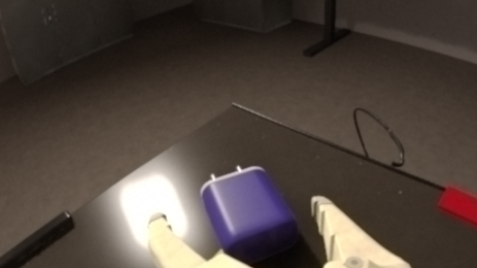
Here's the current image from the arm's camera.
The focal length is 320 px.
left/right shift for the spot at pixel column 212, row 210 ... Left 4.1 cm
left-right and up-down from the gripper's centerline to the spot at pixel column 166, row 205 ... Left 8.1 cm, then down 2.9 cm
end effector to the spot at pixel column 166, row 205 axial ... 3.6 cm
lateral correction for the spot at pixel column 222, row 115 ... Left 5.7 cm
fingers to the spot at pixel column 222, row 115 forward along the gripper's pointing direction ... 14.1 cm
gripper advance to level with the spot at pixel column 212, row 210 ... 0.5 cm
